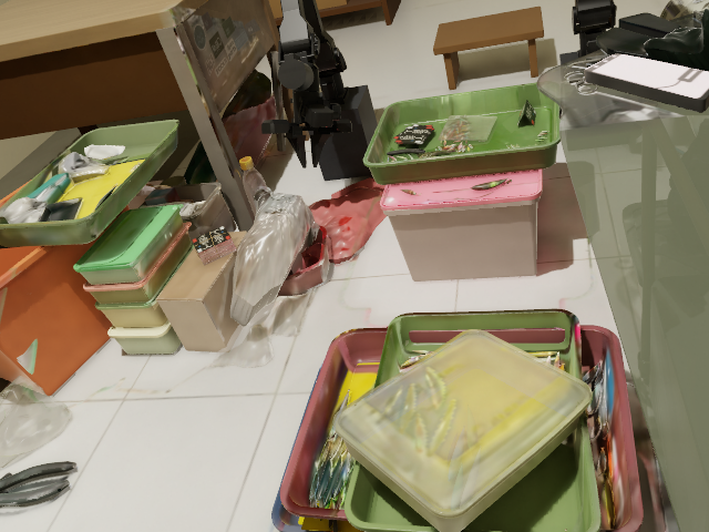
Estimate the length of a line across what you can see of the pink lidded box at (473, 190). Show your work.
Real size ≈ 28.8 cm
Edge pixels: (381, 200), (542, 184)
Size in the image = √((542 − 381)² + (200 − 184)²) = 162 px
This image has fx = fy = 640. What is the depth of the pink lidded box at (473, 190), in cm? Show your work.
Depth = focal length × real size ÷ size in the image = 640 × 28.8 ÷ 162 = 113.8 cm
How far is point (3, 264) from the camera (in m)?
1.361
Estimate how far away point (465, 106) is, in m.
1.336
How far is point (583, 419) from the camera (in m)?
0.728
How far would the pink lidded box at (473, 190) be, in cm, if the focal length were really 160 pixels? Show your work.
Depth = focal length × real size ÷ size in the image = 160 × 28.8 ÷ 162 = 28.4 cm
